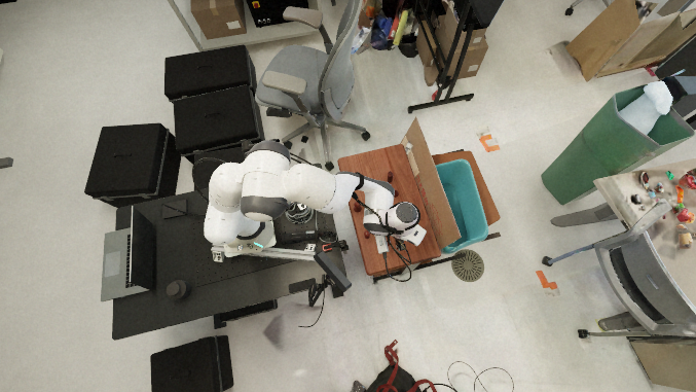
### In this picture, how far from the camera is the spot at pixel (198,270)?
1.38 metres

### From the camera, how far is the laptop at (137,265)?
1.25 metres

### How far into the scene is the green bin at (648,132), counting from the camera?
1.50 metres

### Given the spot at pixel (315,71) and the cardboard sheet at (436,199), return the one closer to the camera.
the cardboard sheet at (436,199)

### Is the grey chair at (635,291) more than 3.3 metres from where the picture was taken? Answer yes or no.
no

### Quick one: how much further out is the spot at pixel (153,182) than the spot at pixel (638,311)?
0.66 metres

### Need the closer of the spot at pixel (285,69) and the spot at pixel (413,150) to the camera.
the spot at pixel (413,150)

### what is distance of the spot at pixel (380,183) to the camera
1.01 metres

